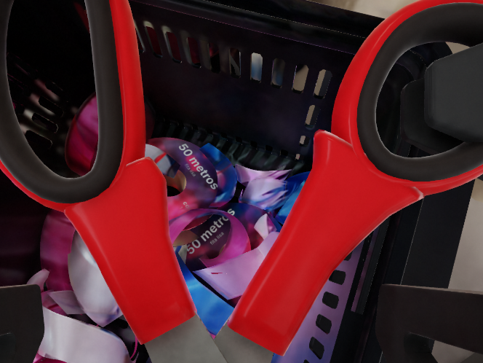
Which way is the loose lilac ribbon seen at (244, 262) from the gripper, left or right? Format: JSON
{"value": "right"}
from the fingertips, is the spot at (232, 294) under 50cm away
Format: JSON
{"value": true}
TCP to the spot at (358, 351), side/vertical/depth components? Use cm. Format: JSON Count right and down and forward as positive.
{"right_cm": 7.3, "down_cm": 6.4, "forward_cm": 7.9}
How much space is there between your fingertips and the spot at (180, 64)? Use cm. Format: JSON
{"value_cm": 23.7}
